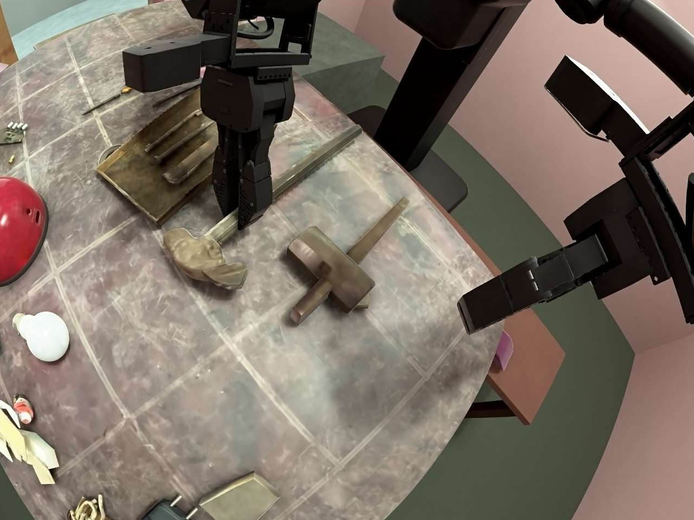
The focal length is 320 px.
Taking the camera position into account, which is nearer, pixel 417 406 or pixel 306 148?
pixel 417 406

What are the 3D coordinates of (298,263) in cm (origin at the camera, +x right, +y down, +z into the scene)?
(-5.7, 0.4, 38.0)

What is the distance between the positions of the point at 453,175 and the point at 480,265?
85.4 cm

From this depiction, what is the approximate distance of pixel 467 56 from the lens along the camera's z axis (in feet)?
2.00

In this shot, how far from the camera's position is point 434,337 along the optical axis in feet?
1.36

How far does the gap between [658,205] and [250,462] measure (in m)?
0.41

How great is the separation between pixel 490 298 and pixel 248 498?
0.29 meters

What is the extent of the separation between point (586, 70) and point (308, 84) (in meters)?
0.53

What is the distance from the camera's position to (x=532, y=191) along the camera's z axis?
5.714 feet

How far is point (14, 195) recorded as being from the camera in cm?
25.6

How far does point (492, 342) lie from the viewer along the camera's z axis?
1.427 ft

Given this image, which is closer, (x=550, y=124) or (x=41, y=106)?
(x=41, y=106)

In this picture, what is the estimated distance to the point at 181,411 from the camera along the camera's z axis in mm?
295

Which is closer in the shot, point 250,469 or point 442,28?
point 250,469

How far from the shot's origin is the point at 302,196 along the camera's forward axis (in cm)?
45.1

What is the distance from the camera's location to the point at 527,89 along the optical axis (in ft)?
4.59

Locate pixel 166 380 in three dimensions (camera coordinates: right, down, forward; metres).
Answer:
(-0.199, 0.133, 0.304)
